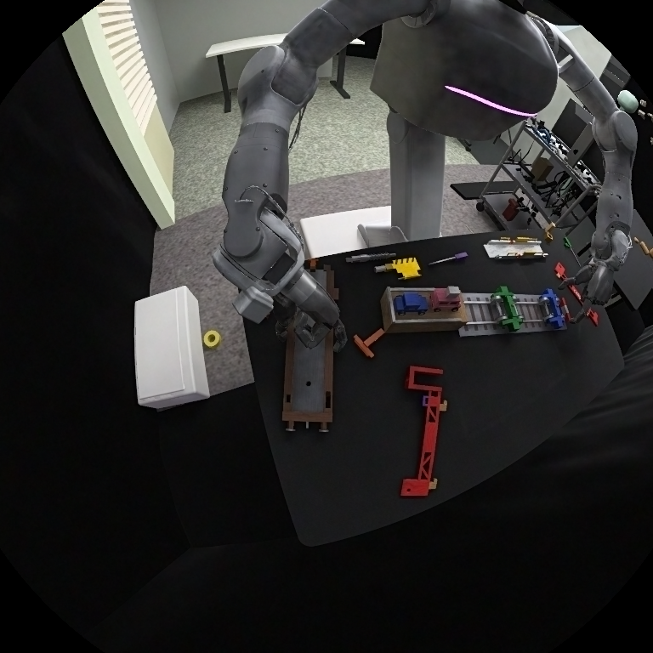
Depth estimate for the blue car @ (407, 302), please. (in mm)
489 millimetres
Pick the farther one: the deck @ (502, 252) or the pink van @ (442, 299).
the deck
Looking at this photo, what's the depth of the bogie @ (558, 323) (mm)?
548 millimetres
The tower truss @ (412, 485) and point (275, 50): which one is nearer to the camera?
point (275, 50)
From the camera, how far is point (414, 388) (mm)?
495 millimetres
